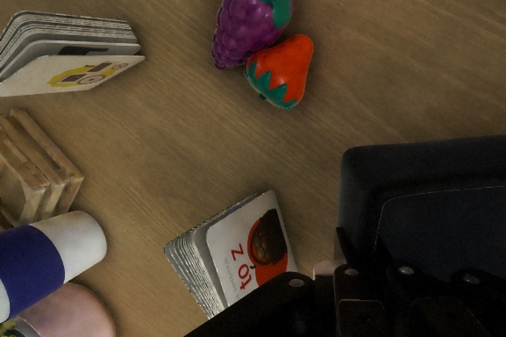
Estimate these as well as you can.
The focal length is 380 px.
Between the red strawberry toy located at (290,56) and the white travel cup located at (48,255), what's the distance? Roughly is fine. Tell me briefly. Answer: About 12 inches apart.
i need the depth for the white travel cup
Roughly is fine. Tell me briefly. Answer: 15 inches.
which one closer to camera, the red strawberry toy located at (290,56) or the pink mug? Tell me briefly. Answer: The red strawberry toy is closer to the camera.
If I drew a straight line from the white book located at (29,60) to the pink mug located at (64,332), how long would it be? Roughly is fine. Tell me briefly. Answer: 12 inches or so.
